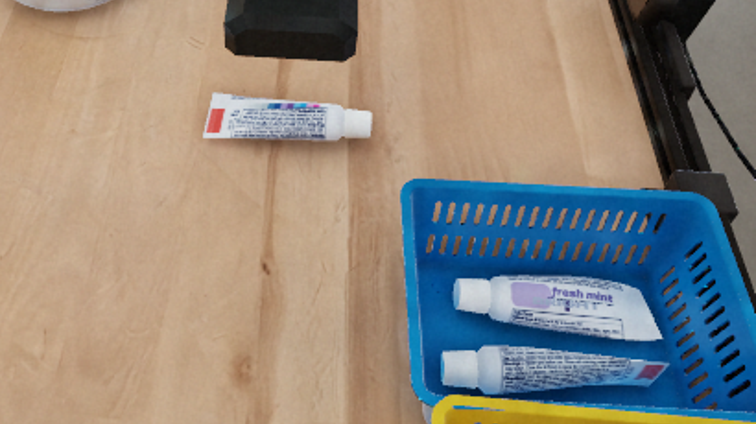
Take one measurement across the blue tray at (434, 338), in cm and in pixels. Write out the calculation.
Real span ≈ 15.4 cm
Edge pixels: (405, 302), (748, 298)
Apparent span = sqrt((748 - 405)^2 + (302 - 298)^2) = 343 px
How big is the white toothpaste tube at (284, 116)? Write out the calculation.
Real span ≈ 8.4 cm
Edge pixels: (208, 115), (344, 118)
Apparent span = sqrt((344 - 208)^2 + (118 - 115)^2) = 136 px
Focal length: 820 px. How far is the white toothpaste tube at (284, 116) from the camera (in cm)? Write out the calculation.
Distance from the camera = focal length * real span / apparent span = 820 * 8.4 / 136 = 50.6 cm
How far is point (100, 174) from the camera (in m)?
0.48
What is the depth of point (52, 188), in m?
0.47
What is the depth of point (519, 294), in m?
0.41
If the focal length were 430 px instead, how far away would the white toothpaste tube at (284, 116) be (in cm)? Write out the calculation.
Distance from the camera = focal length * real span / apparent span = 430 * 8.4 / 136 = 26.6 cm
